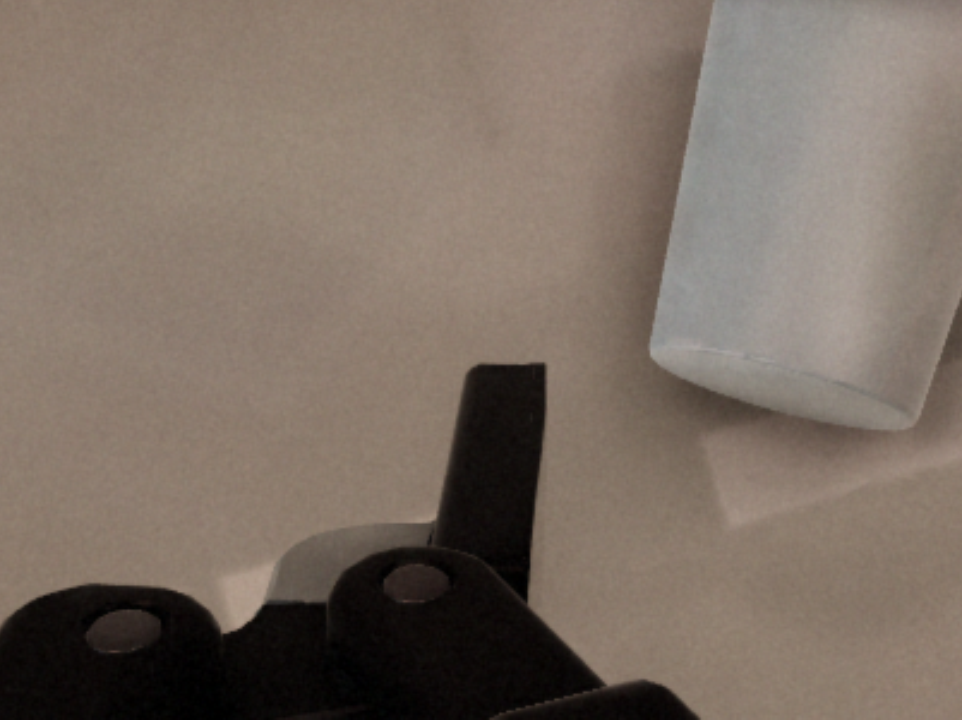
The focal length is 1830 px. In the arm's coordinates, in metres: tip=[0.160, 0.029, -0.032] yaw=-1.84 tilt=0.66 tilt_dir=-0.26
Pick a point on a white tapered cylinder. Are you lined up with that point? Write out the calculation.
White tapered cylinder: at (788, 310)
Spot straight below the gripper: (824, 540)
Offset right in the image ≈ -0.009 m
Offset up in the image ≈ 0.021 m
Image right, in the arm's axes = (cos(yaw), sin(yaw)) = (cos(-1.84), sin(-1.84)) = (-0.266, -0.964)
Image up, in the arm's axes = (-sin(yaw), cos(yaw)) = (0.964, -0.266)
Move = offset right * image right + offset up * image up = -0.009 * (-0.266, -0.964) + 0.021 * (0.964, -0.266) = (0.023, 0.003) m
Target = tip + move = (0.160, 0.029) + (0.023, 0.003) = (0.183, 0.032) m
Length of the move = sqrt(0.023^2 + 0.003^2) = 0.023 m
Lined up (within 0.02 m)? 0.023 >= 0.02, so no
